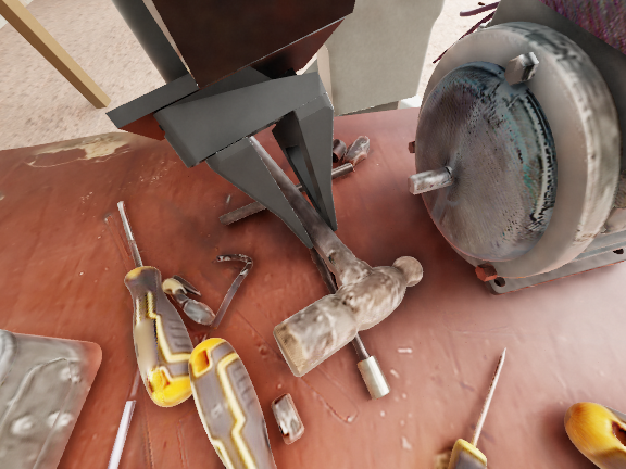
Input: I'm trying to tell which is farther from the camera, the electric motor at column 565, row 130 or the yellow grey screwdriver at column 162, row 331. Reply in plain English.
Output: Of the electric motor at column 565, row 130 and the yellow grey screwdriver at column 162, row 331, the more distant from the viewpoint is the yellow grey screwdriver.
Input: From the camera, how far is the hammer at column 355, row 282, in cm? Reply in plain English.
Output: The image puts the hammer at column 355, row 282 at a depth of 13.6 cm.
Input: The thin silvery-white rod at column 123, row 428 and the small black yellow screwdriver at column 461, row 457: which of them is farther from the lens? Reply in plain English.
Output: Comparing the thin silvery-white rod at column 123, row 428 with the small black yellow screwdriver at column 461, row 457, the object at greater depth is the thin silvery-white rod.
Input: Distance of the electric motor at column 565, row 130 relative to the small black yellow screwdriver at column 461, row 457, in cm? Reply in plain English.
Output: The direct distance between the small black yellow screwdriver at column 461, row 457 and the electric motor at column 565, row 130 works out to 13.8 cm.
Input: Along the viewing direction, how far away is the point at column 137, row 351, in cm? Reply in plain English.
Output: The z-distance from the camera to the point at column 137, row 351 is 14.2 cm.
